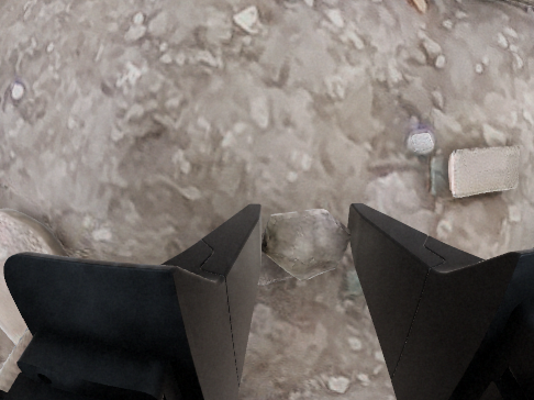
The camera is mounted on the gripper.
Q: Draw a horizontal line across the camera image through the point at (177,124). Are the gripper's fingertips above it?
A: no
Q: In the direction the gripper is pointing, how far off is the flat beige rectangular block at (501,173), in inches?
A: approx. 1.8 inches
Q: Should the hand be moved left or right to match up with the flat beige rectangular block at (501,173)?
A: right
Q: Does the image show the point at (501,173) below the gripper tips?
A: no
